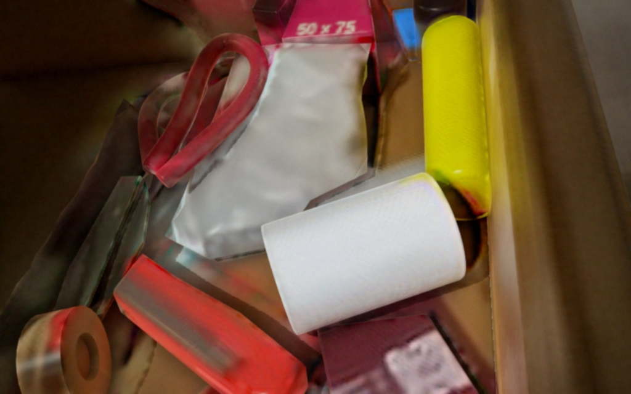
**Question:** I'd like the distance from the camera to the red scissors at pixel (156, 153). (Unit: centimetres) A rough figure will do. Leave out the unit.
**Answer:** 24

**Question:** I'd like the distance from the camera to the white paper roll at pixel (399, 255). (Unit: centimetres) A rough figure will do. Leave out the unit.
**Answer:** 18

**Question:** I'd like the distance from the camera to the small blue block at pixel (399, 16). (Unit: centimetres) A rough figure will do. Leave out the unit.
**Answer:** 30

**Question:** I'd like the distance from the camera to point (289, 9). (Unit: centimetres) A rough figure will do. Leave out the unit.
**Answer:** 29

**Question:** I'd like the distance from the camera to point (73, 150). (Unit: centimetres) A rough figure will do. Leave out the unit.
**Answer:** 30

